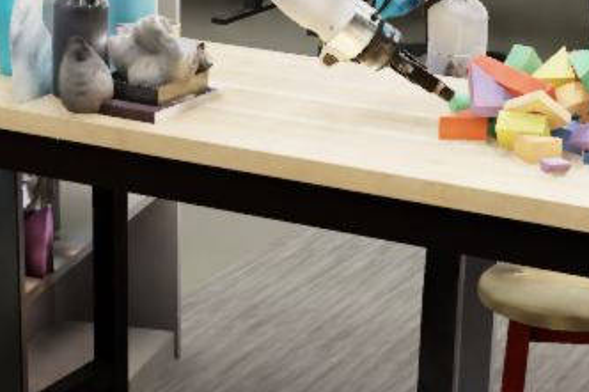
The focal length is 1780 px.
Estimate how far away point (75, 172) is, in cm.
283.0
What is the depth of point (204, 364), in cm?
434.7
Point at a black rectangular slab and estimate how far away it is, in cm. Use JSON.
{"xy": [123, 89], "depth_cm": 283.0}
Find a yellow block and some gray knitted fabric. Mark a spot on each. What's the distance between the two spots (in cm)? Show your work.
Yellow block: pixel (506, 126), depth ≈ 267.6 cm
Gray knitted fabric: pixel (149, 61), depth ≈ 286.6 cm
Difference across the image ≈ 57.4 cm
Depth difference = 286.6 - 267.6 = 19.0 cm
Straight-line distance = √(difference across the image² + depth difference²) = √(57.4² + 19.0²) = 60.5 cm
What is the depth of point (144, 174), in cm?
277.4
